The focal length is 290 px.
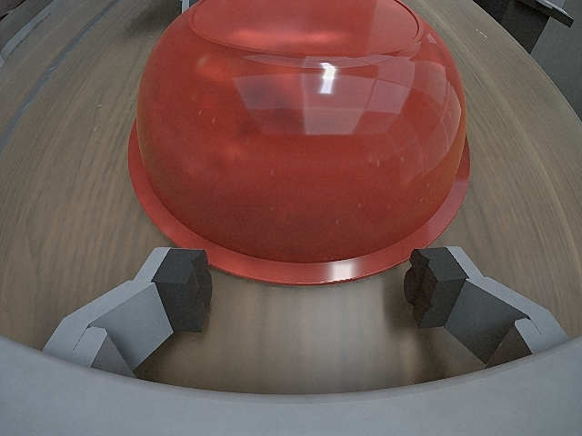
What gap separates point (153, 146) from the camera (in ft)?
0.270

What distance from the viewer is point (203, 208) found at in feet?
0.272

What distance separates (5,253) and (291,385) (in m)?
0.148

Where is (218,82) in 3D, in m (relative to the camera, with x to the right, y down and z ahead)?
(-0.018, -0.034, 0.066)

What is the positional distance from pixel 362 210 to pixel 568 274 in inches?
4.67

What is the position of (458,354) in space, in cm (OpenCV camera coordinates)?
(5.8, 4.7, 8.0)

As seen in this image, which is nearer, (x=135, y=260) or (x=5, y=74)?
(x=135, y=260)

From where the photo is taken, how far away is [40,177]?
114 millimetres

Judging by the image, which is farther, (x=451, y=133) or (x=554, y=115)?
(x=554, y=115)

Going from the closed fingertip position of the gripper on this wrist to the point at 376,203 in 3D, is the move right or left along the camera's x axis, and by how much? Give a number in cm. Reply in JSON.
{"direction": "right", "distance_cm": 1.7}

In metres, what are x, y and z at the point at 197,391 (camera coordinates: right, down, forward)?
(-0.012, 0.023, 0.032)

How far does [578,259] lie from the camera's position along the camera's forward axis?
0.309 ft

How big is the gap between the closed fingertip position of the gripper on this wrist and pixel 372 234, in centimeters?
2.1

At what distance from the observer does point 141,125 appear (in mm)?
86

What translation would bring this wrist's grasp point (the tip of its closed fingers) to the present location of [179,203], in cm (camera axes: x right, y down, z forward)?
(-4.2, -1.9, 0.6)

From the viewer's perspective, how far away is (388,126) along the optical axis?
67mm

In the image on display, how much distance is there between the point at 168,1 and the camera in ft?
0.705

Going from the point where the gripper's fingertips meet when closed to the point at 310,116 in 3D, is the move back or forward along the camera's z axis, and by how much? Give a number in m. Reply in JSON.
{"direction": "back", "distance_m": 0.018}

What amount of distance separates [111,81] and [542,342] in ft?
0.760

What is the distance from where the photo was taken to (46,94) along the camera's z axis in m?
0.151

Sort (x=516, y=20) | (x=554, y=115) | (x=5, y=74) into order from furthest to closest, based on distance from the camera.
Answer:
(x=516, y=20) → (x=5, y=74) → (x=554, y=115)

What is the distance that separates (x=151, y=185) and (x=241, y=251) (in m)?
0.046

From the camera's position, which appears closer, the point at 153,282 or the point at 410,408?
the point at 410,408

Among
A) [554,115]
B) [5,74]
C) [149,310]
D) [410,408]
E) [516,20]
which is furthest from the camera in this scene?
[516,20]

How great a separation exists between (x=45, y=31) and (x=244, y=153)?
43.9 cm

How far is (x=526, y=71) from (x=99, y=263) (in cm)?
33.0

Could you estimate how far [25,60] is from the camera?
194 mm
